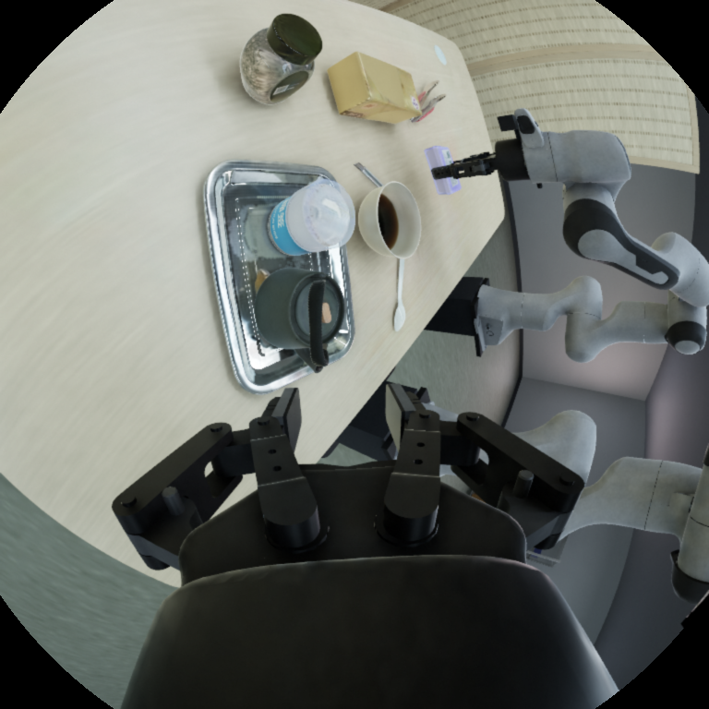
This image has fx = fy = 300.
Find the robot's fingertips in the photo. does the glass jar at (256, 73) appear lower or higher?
In the photo, the glass jar at (256, 73) appears higher than the robot's fingertips.
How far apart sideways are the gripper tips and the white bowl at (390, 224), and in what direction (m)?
Close to 0.084 m to the right.
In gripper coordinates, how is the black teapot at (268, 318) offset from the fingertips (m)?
The hand-frame displacement from the fingertips to the black teapot at (268, 318) is 0.075 m to the left, 0.026 m up and 0.163 m forward.
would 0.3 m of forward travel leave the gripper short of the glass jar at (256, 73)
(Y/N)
N.
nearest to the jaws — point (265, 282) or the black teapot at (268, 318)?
It's the black teapot at (268, 318) that's closer.
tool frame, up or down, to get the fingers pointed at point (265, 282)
In the gripper's own frame, the vertical direction toward point (265, 282) is up.
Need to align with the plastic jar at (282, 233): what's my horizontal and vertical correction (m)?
About 0.061 m to the left and 0.117 m up.
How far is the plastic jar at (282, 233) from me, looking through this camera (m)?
Roughly 0.288 m from the viewpoint.
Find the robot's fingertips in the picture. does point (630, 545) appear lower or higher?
Point (630, 545) is lower in the picture.
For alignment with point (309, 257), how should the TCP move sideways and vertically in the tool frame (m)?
0.037 m to the left and 0.095 m up in the tool frame.
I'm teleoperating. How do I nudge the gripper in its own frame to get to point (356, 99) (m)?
I'd say 0.024 m to the right, 0.339 m up and 0.249 m forward.
